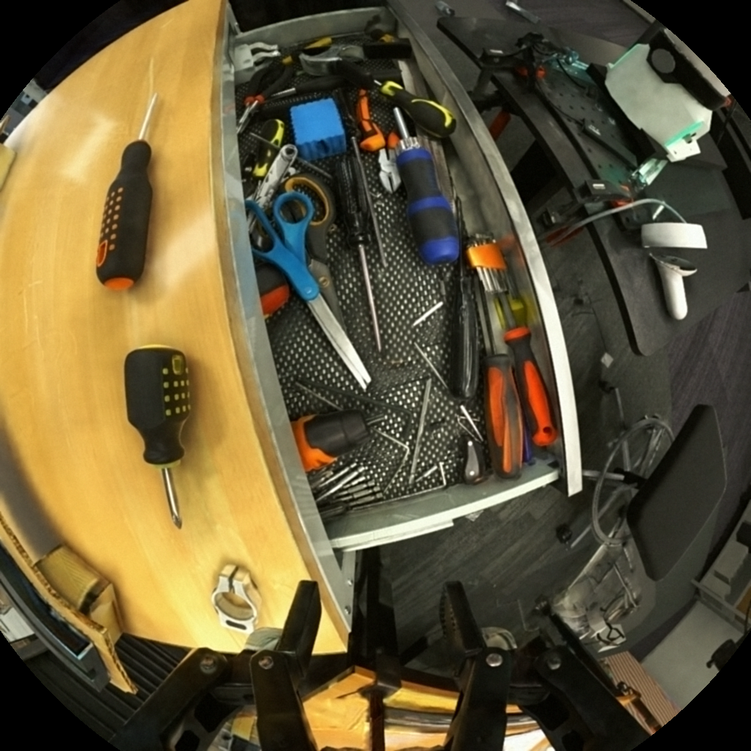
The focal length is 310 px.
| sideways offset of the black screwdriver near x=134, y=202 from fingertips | Left by 14.1 cm. |
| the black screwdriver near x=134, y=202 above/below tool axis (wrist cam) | Up by 18.9 cm. |
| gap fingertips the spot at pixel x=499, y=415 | 18.2 cm. |
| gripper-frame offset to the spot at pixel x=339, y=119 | Left by 3.7 cm / up by 32.1 cm / forward by 16.1 cm. |
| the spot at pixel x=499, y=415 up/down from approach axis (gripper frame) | Up by 4.1 cm. |
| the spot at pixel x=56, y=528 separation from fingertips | 29.6 cm. |
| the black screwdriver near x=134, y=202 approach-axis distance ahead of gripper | 3.7 cm. |
